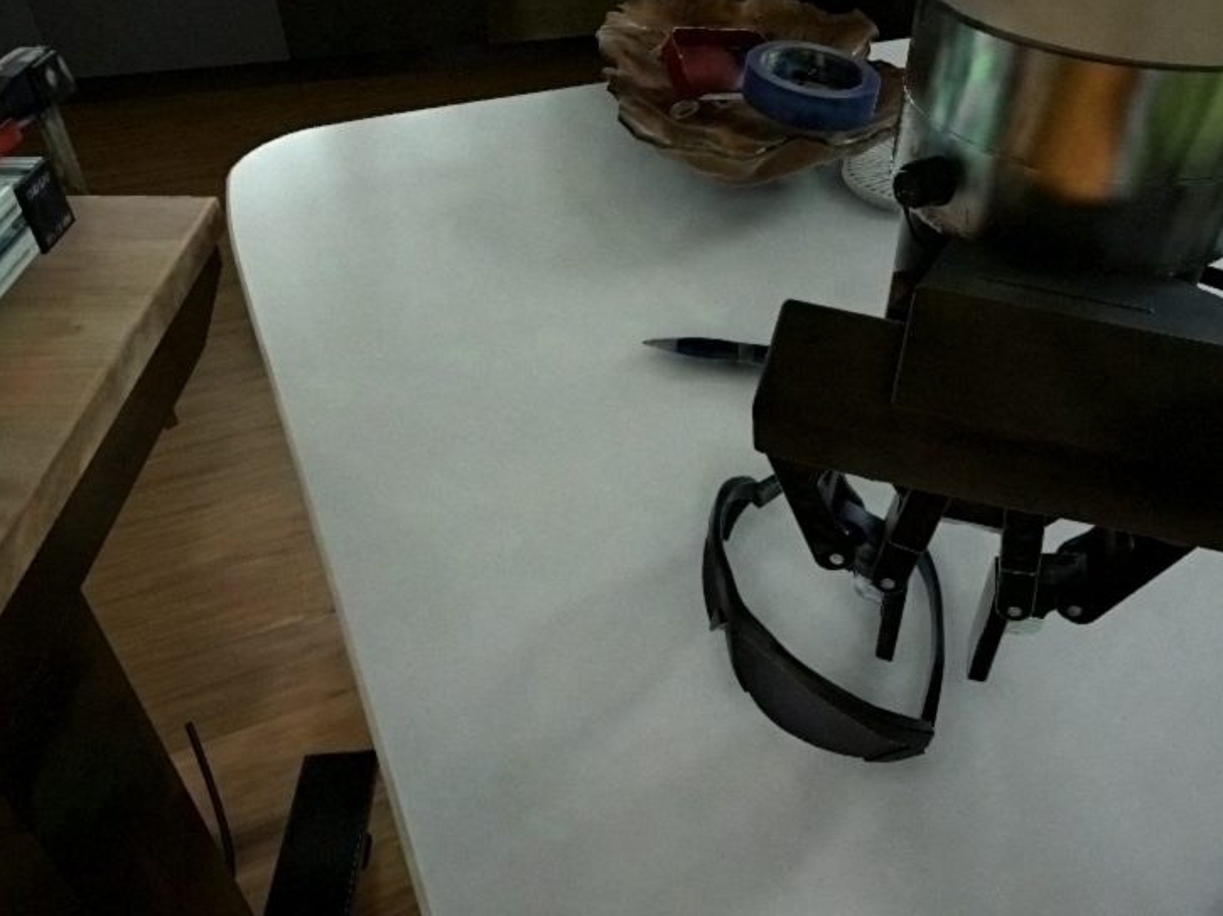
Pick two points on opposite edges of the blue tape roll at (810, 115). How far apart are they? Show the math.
Actual span ≈ 9.4 cm
Edge pixels: (744, 73), (876, 99)
Apparent span = √((876 − 744)² + (99 − 73)²) = 135 px
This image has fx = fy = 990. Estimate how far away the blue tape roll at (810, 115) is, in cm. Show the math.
Distance from the camera = focal length × actual span / apparent span = 990 × 9.4 / 135 = 68.9 cm
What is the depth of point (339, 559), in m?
0.410
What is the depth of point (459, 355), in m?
0.519
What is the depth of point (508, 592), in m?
0.402
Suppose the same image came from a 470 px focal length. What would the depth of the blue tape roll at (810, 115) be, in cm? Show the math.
Distance from the camera = focal length × actual span / apparent span = 470 × 9.4 / 135 = 32.7 cm
